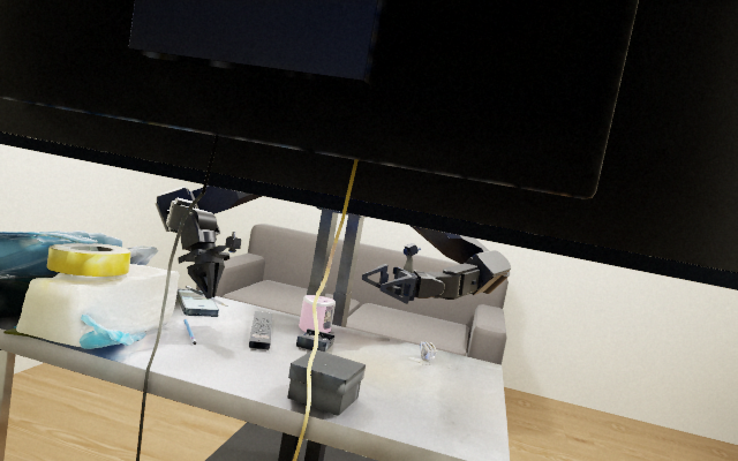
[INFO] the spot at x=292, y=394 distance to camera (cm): 87.6
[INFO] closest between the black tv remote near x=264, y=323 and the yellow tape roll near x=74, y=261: yellow tape roll
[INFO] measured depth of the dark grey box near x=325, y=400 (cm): 85.5
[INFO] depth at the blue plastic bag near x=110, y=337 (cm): 89.7
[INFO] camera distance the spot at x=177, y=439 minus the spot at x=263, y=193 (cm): 143.2
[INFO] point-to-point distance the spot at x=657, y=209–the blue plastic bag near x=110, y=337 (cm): 90.2
